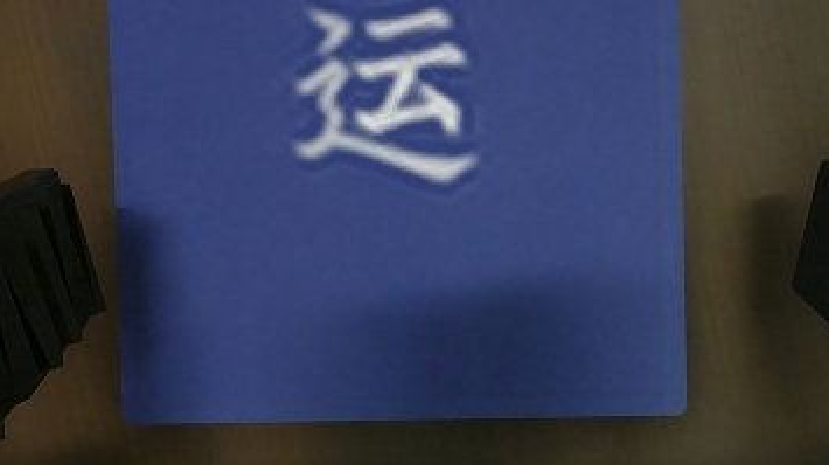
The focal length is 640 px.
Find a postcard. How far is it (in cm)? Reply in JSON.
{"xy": [493, 134], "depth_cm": 10.4}
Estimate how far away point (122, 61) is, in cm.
10.5
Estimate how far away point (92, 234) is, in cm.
10.8
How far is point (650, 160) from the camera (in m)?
0.10
